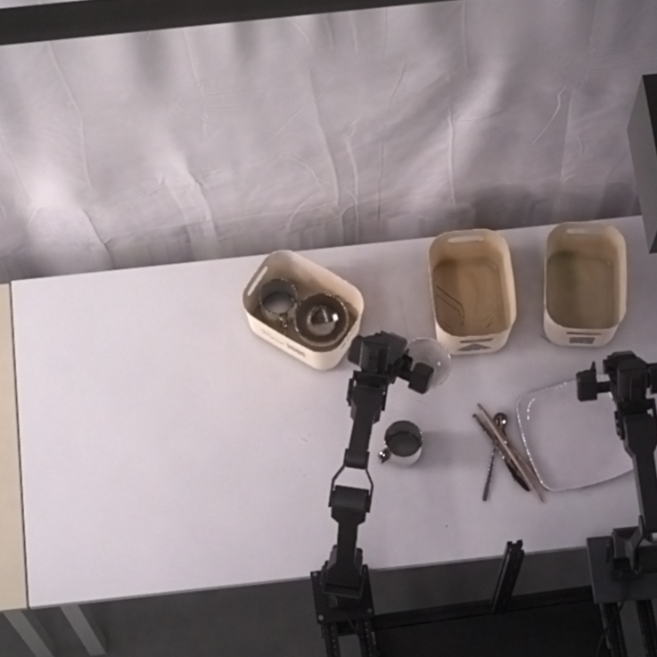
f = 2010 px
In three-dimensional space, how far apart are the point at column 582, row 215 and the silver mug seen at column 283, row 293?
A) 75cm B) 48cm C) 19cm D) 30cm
A)
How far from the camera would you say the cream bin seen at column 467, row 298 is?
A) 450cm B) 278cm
A)
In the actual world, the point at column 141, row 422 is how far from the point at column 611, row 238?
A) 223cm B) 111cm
B)
